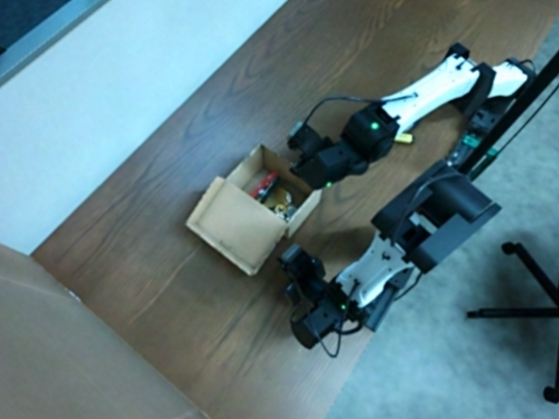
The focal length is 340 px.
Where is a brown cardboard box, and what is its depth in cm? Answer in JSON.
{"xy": [237, 240], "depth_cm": 78.7}
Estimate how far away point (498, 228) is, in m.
1.594
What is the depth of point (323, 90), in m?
1.039
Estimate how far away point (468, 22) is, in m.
1.118
